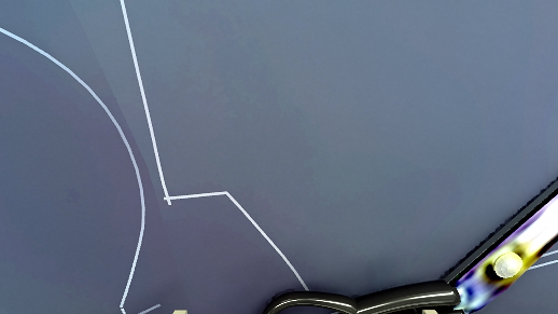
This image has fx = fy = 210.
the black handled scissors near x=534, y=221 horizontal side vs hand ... right
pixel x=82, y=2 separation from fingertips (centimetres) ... 17.5
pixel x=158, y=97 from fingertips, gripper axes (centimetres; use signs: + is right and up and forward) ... (-7.6, 8.4, 4.2)
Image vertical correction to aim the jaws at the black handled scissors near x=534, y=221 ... up
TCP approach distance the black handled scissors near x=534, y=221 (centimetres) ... 4.2
